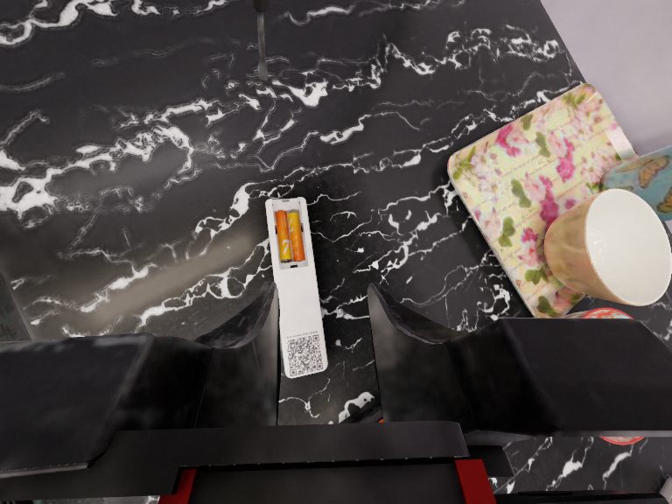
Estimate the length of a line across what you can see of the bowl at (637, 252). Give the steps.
True size ≈ 11.5 cm
Edges: (599, 298), (621, 189)
Size in pixels = √((621 − 599)² + (298 − 189)²) = 111 px
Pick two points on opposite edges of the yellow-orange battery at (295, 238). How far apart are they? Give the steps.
True size ≈ 4.4 cm
Edges: (292, 212), (299, 261)
Size in pixels = √((299 − 292)² + (261 − 212)²) = 49 px
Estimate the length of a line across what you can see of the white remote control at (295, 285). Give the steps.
True size ≈ 14.8 cm
Edges: (285, 198), (307, 374)
Size in pixels = √((307 − 285)² + (374 − 198)²) = 177 px
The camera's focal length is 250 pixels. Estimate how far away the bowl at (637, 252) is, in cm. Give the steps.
Depth = focal length × true size ÷ size in pixels = 250 × 11.5 ÷ 111 = 25.9 cm
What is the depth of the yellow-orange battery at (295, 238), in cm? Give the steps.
Depth = focal length × true size ÷ size in pixels = 250 × 4.4 ÷ 49 = 22.4 cm
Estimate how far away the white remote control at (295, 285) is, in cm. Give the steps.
Depth = focal length × true size ÷ size in pixels = 250 × 14.8 ÷ 177 = 20.9 cm
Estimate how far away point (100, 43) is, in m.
0.221
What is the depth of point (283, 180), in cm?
24.0
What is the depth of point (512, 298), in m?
0.280
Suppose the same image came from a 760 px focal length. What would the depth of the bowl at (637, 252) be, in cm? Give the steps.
Depth = focal length × true size ÷ size in pixels = 760 × 11.5 ÷ 111 = 78.7 cm
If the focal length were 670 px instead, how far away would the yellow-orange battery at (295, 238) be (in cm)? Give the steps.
Depth = focal length × true size ÷ size in pixels = 670 × 4.4 ÷ 49 = 60.2 cm
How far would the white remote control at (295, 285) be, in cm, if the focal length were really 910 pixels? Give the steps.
Depth = focal length × true size ÷ size in pixels = 910 × 14.8 ÷ 177 = 76.1 cm
